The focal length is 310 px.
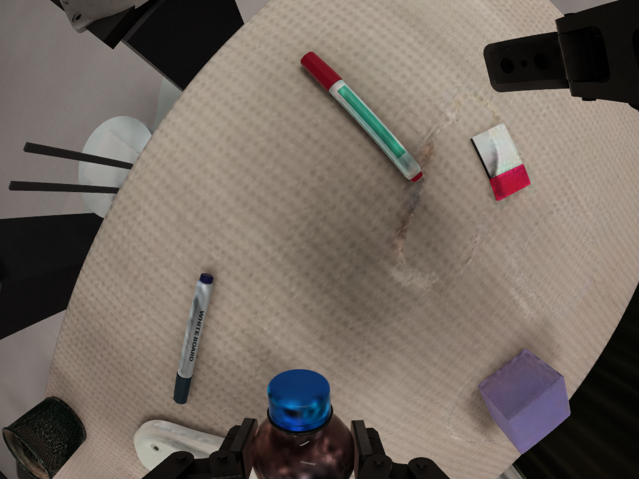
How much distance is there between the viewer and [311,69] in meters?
0.228

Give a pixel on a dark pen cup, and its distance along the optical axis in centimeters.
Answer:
[68,417], 26.0 centimeters

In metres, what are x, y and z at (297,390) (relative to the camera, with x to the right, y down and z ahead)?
(-0.010, 0.066, 0.123)

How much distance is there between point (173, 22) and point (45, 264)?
1.376 ft

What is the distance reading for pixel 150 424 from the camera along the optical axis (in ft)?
0.866

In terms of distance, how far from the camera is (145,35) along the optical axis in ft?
0.821

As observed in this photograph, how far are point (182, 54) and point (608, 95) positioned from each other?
437mm

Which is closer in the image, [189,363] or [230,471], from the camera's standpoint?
[230,471]

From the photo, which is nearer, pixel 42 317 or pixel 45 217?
pixel 42 317

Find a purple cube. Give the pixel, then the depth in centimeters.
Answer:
[530,416], 20.6 centimeters

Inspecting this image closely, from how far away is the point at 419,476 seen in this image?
95 mm

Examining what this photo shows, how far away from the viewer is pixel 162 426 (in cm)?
26.2

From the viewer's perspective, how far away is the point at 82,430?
0.272 m

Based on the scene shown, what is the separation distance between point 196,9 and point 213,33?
0.222ft

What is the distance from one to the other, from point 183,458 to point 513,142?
0.339 metres

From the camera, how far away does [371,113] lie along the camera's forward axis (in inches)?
9.11

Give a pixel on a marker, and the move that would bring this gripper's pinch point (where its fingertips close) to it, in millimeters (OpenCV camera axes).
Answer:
(352, 99), offset (36, -224, 80)

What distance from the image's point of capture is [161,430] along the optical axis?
0.849 ft

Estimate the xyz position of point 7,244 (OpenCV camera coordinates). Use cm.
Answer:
(-49.6, 0.8, 31.1)

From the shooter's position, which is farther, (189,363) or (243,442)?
(189,363)
